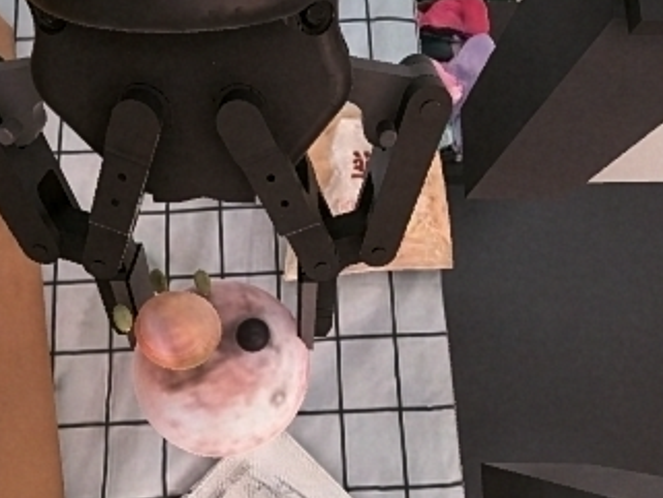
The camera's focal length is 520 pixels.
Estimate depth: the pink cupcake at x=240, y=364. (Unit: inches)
7.1 in
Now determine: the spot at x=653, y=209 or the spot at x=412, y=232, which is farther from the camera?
The spot at x=653, y=209
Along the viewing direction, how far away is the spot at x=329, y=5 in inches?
5.1 in
